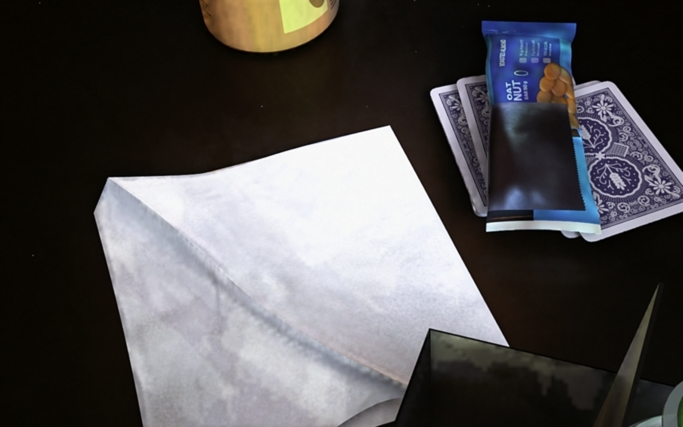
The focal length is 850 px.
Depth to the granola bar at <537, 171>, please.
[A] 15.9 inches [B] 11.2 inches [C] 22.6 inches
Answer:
[A]
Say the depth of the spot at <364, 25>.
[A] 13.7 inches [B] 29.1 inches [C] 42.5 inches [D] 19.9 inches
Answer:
[D]
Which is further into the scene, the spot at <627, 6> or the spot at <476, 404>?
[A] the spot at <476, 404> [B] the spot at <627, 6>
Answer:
[B]
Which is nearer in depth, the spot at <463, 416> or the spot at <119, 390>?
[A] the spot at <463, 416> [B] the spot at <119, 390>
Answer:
[A]
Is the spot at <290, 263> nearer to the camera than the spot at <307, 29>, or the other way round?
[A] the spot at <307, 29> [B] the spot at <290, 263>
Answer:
[B]
